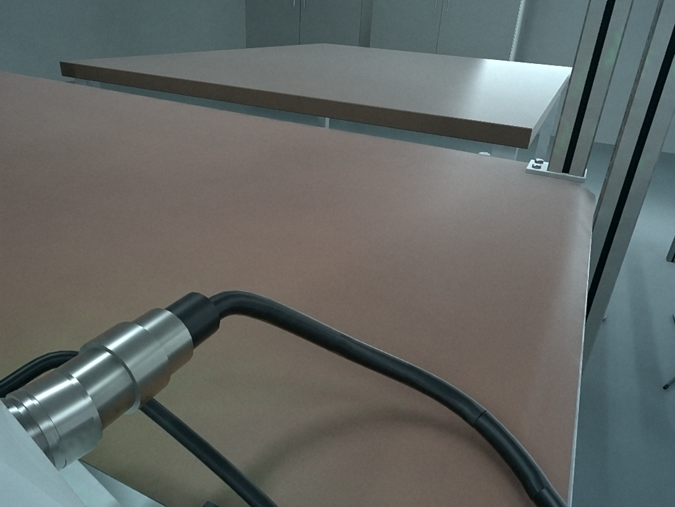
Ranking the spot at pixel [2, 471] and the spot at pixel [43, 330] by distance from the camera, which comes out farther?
The spot at pixel [43, 330].
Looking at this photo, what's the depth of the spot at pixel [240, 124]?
Somewhere near 28.8in.
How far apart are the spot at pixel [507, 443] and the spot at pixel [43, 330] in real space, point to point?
It's about 9.2in.
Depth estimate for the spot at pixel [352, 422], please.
Looks like 8.6in.
